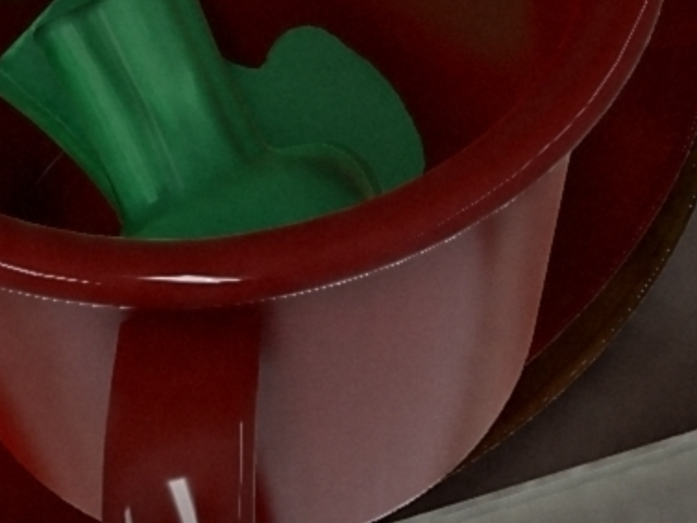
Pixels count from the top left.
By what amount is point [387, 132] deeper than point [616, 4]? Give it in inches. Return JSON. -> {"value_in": 2.9}
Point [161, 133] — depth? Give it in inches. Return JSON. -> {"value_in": 7.1}
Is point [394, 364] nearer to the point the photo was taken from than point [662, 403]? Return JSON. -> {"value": true}
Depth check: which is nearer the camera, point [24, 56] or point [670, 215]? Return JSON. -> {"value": "point [24, 56]"}
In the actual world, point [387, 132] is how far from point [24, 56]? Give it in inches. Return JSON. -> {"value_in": 2.0}
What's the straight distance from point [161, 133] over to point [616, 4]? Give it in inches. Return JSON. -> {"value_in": 2.5}
